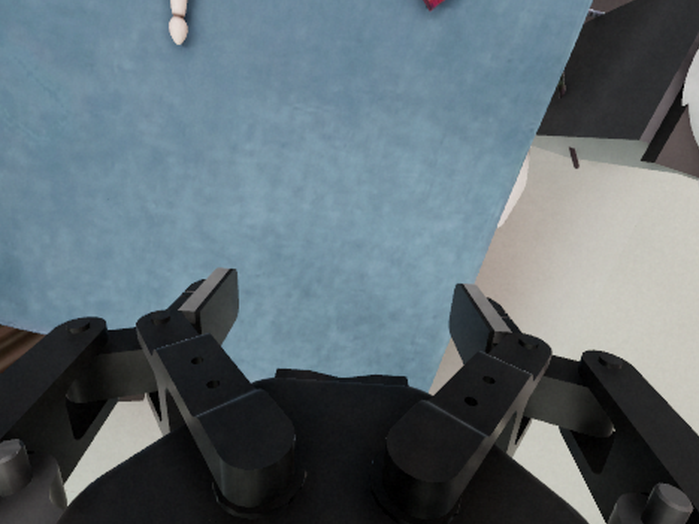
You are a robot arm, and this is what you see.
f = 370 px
- the surface at 596,415 depth: 97mm
- lens-to-surface at 315,397 distance: 79mm
- sensor-to-surface at 668,90 distance: 302mm
